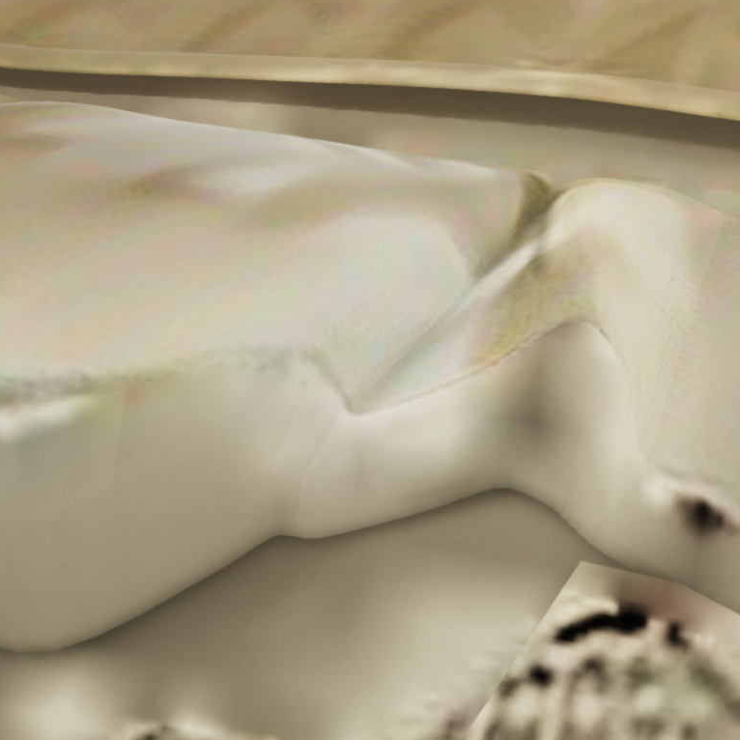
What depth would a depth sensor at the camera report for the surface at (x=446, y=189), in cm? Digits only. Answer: 19.7
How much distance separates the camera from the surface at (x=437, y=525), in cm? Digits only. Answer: 17.9
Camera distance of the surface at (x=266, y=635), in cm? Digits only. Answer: 17.3
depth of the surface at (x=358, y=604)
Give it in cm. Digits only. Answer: 17.3
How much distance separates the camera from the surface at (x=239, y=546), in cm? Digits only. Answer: 17.9
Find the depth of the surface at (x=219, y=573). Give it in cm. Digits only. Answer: 18.0
